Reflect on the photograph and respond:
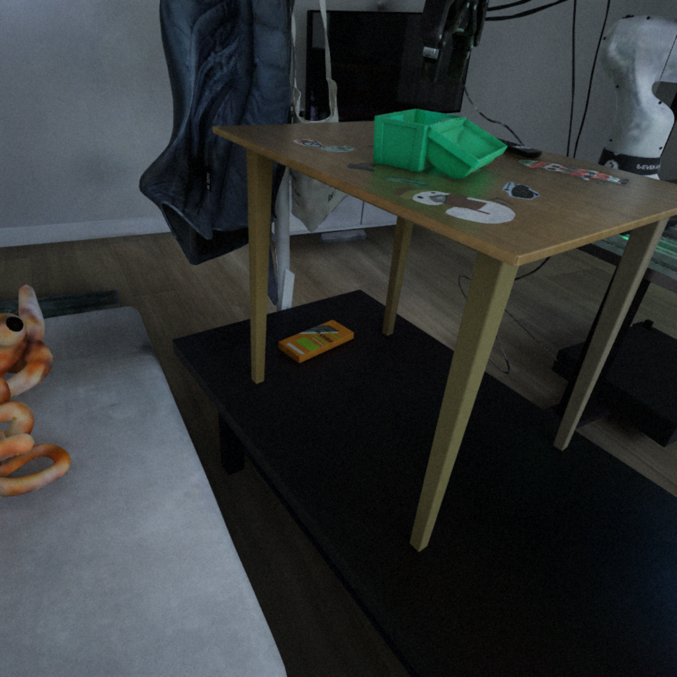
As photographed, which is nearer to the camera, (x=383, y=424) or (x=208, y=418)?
(x=383, y=424)

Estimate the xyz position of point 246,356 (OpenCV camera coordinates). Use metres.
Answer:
(-0.222, 0.042, 1.176)

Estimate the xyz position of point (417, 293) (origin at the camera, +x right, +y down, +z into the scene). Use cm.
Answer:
(39.7, -22.4, 245.3)

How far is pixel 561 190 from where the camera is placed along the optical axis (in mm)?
650

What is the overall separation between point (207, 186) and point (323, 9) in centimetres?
44.1

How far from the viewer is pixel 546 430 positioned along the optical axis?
3.415 ft

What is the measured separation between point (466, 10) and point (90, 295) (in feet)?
6.464

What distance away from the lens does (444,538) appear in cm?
79.3

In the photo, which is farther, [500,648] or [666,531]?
[666,531]

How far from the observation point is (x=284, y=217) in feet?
4.105

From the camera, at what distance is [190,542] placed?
745mm

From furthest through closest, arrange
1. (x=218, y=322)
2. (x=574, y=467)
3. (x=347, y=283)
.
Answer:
(x=347, y=283)
(x=218, y=322)
(x=574, y=467)

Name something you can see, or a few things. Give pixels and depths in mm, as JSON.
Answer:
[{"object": "orange carton", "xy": [324, 332], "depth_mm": 1256}, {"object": "green storage box", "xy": [439, 137], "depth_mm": 627}]

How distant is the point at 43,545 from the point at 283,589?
56.6 centimetres

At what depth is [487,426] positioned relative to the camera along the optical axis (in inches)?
40.76

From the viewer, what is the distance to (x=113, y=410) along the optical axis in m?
0.968

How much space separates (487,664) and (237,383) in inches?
27.38

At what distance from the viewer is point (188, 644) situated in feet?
2.047
